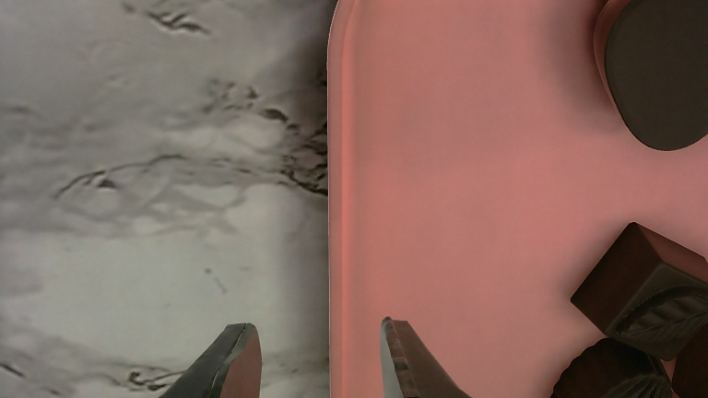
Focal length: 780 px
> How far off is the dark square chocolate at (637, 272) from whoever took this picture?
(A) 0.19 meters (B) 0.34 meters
(A) 0.19 meters
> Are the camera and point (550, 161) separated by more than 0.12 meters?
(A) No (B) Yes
(B) Yes
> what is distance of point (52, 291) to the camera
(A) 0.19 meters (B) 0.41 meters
(A) 0.19 meters
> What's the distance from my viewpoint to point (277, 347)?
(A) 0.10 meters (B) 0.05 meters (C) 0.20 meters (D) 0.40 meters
(C) 0.20 meters
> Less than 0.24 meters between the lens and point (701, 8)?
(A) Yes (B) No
(A) Yes
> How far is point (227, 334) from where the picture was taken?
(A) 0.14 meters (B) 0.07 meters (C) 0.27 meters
(A) 0.14 meters
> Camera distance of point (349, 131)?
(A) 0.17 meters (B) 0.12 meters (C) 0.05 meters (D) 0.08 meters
(A) 0.17 meters
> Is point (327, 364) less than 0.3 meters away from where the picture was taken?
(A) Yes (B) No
(A) Yes
